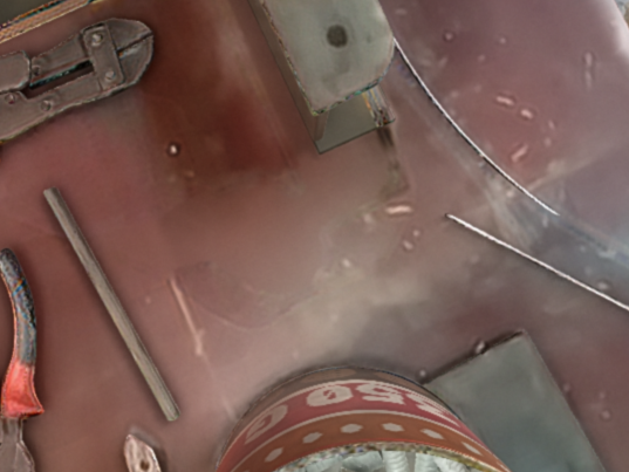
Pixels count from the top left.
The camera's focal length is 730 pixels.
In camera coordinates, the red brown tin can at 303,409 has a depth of 30cm.
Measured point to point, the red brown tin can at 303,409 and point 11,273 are 18cm apart.
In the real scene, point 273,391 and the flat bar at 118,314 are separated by 9cm, point to point.
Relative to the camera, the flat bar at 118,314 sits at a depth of 38cm.
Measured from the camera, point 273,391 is 38cm away.
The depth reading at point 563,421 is 39cm.
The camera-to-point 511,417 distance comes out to 39cm.
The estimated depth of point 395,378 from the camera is 37cm.
